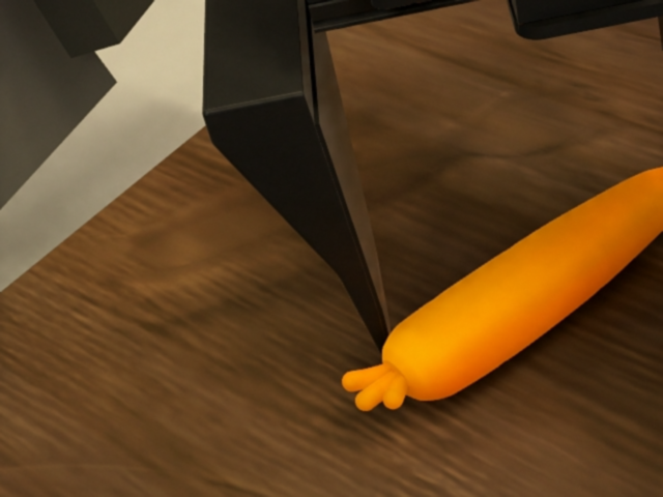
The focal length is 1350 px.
Estimate the camera's range to the orange handled fork at (559, 262).
1. 0.308 m
2. 0.172 m
Answer:
1.
Now find how far pixel (505, 447) is from pixel (595, 242).
1. 0.053 m
2. 0.247 m
3. 0.114 m
Answer:
1.
how far away is pixel (603, 35) from the camera in this shot
1. 0.103 m
2. 0.204 m
3. 0.794 m
4. 0.402 m
Answer:
4.
I'd like the distance from the camera to pixel (595, 242).
1. 1.031 m
2. 0.311 m
3. 0.692 m
4. 0.464 m
Answer:
2.
